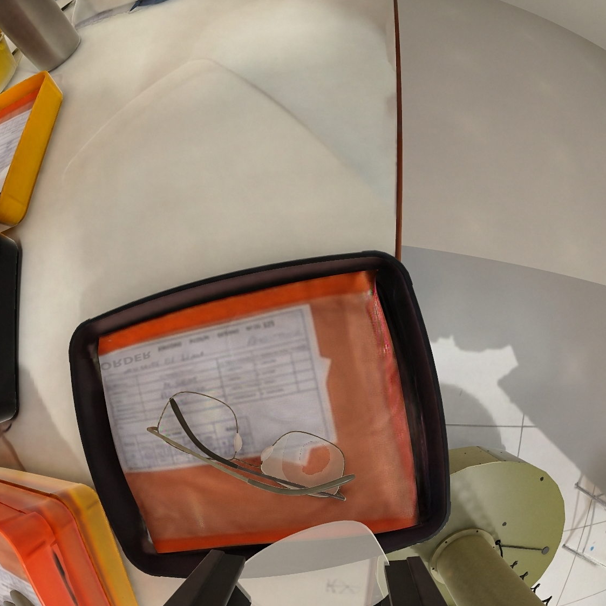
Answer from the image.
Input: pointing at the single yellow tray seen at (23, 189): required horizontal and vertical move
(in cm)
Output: That's 29.1 cm left and 23.0 cm up.
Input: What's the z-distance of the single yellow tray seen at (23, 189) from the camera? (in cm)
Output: Maybe 19.5 cm.
